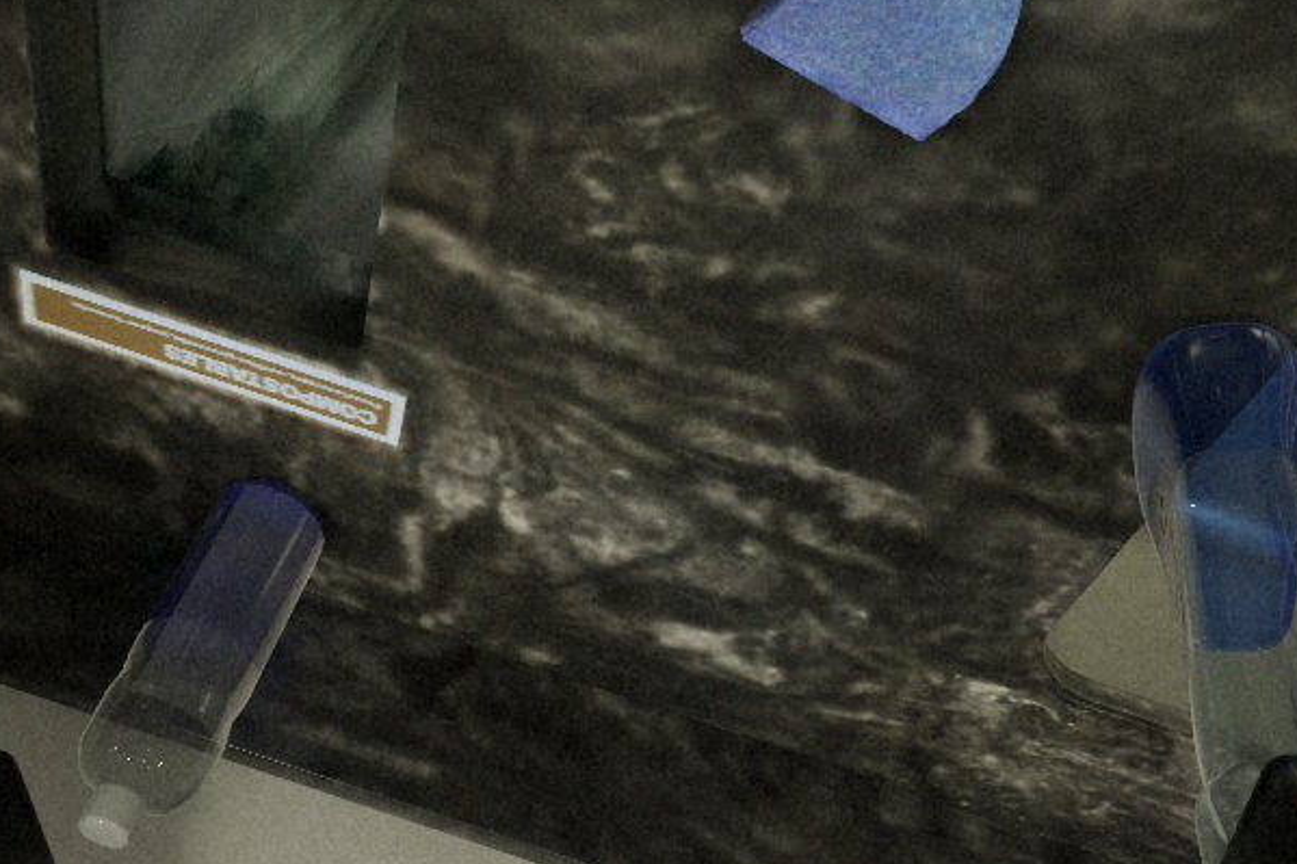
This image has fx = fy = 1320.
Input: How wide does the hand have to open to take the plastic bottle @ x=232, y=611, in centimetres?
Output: ~5.6 cm
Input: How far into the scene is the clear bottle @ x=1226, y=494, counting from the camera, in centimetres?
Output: ~40.3 cm
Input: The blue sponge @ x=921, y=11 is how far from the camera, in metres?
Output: ~0.390 m
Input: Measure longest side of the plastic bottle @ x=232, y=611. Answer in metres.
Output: ~0.161 m
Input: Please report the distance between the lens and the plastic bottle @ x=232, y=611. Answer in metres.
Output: ~0.596 m
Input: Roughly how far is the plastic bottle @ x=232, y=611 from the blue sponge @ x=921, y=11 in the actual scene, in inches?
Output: ~15.1 in
